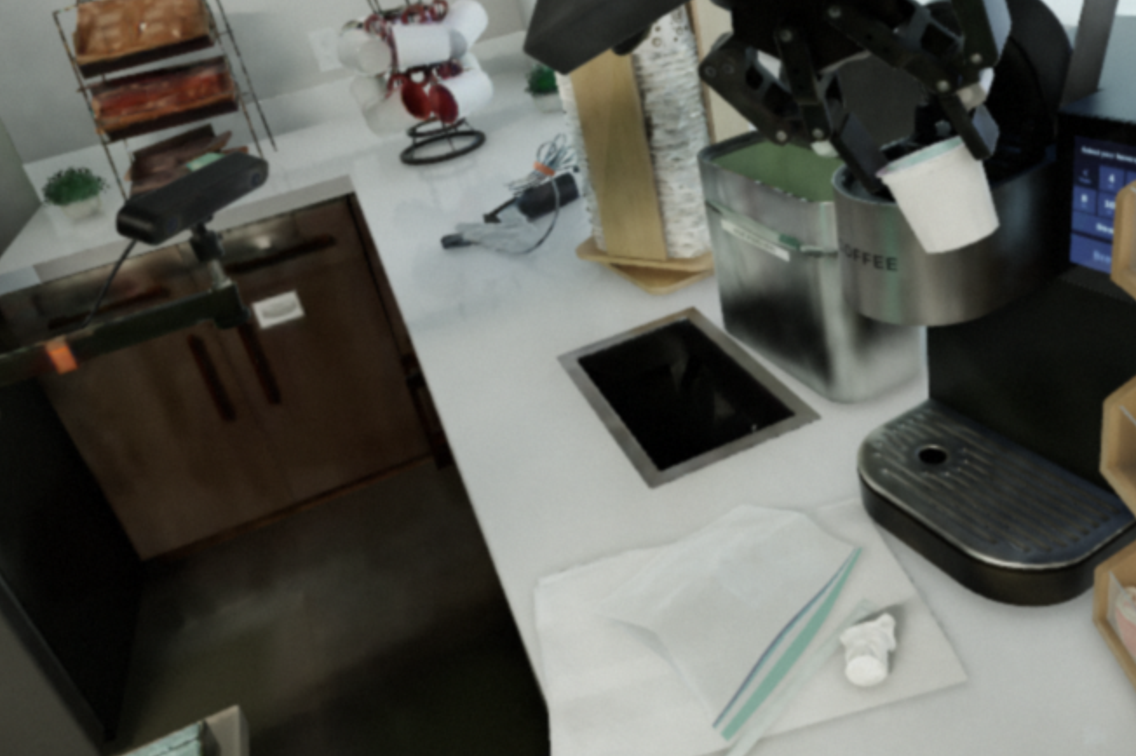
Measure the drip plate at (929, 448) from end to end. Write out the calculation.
Actual size: about 19.1 cm
Edge pixels: (869, 433), (1093, 551)
Size in pixels = sqrt((1093 - 869)^2 + (551 - 433)^2) = 253 px
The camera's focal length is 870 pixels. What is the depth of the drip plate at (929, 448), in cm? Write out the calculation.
Distance = focal length * actual size / size in pixels = 870 * 19.1 / 253 = 65.7 cm
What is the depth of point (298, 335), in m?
2.09
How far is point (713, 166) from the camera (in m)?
0.91
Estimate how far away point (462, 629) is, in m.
1.85
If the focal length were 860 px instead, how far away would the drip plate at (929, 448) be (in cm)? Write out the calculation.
Distance = focal length * actual size / size in pixels = 860 * 19.1 / 253 = 64.9 cm
